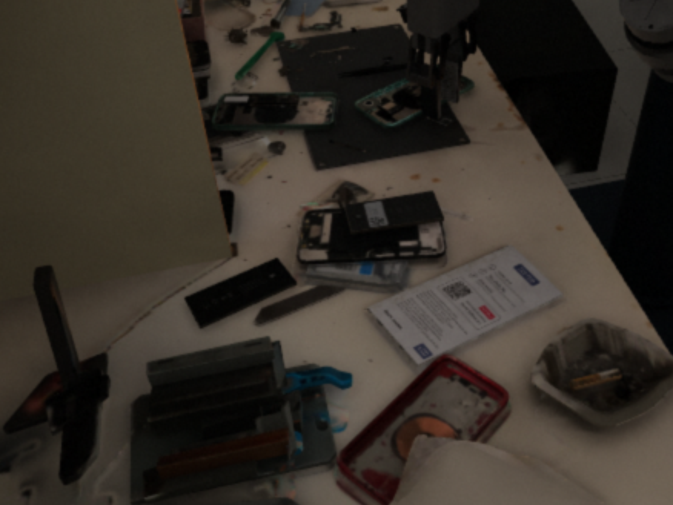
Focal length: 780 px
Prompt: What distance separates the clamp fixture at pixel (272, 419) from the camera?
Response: Around 0.603 meters.

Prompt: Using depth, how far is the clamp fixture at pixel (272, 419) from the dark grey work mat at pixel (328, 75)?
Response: 0.582 meters

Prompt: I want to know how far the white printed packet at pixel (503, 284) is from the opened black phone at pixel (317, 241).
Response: I'd say 0.194 meters.

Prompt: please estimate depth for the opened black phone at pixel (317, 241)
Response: The camera is 0.799 meters from the opened black phone at pixel (317, 241).

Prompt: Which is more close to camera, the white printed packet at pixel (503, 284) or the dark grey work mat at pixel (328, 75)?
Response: The white printed packet is closer.

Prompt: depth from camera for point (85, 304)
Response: Point (85, 304) sits about 0.769 meters away.

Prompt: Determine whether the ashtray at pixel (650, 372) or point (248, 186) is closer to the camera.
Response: The ashtray at pixel (650, 372) sits closer.

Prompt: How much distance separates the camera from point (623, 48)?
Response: 2.487 meters, roughly.

